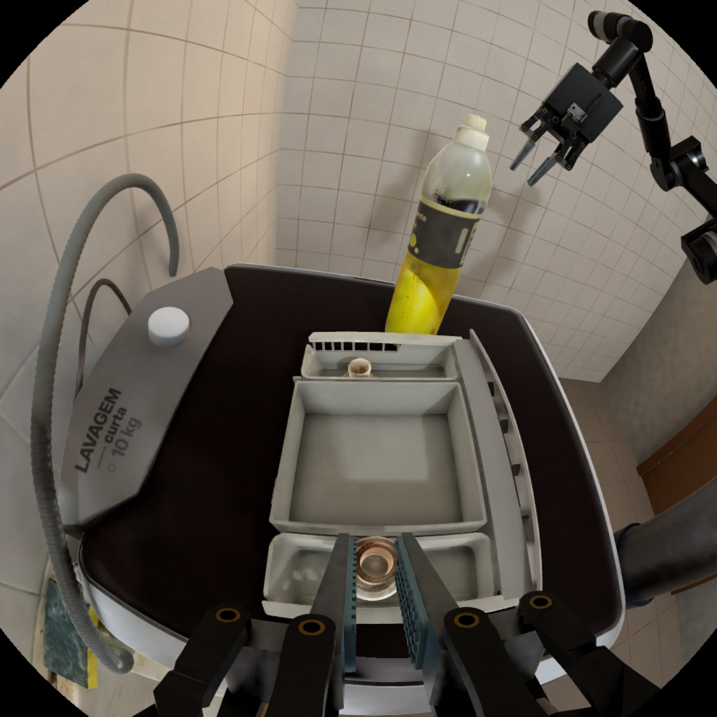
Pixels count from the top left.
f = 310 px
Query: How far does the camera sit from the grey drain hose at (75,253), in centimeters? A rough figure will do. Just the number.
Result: 16
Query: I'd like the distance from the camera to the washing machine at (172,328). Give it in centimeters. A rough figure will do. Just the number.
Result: 26
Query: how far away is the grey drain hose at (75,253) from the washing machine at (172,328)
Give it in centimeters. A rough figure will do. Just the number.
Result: 12
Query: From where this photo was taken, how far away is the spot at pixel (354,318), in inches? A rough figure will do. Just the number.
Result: 14
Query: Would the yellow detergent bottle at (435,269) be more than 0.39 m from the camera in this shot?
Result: no
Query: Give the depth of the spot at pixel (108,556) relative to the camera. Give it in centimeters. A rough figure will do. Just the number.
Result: 14
